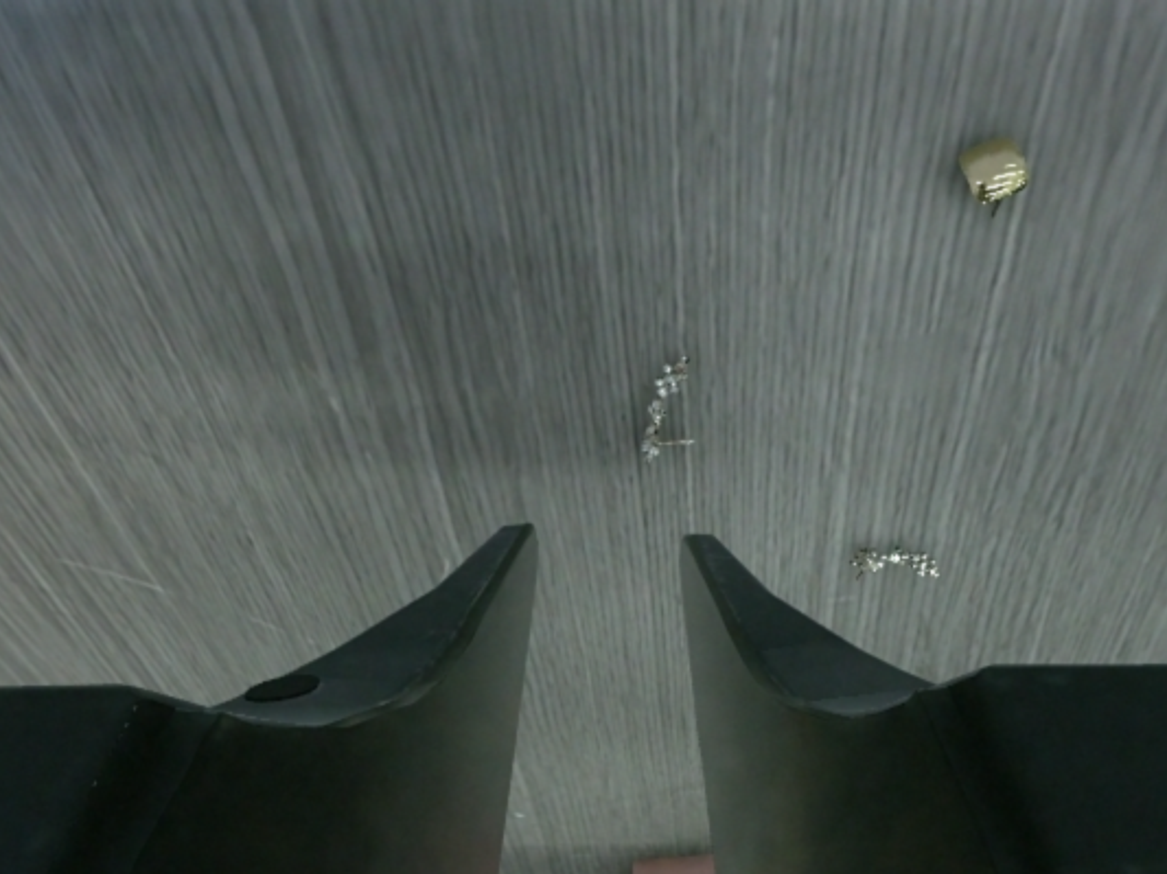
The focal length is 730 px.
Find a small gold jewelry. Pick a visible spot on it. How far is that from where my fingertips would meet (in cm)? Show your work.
Where the fingertips would meet: at (604, 521), depth ~ 14.2 cm
Small gold jewelry: at (988, 174), depth ~ 13.8 cm
Ahead = object depth - fingertip depth = 13.8 - 14.2 = -0.4 cm
Right of the fingertips ~ 7.2 cm
Down from the fingertips ~ -6.6 cm
Straight-line distance = sqrt(ahead**2 + right**2 + down**2) = sqrt((-0.4)**2 + 7.2**2 + (-6.6)**2) = 9.8 cm
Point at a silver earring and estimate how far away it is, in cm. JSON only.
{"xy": [922, 564], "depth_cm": 20.2}
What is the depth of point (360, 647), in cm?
8.5
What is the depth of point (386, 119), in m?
0.140
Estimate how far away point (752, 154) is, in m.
0.143
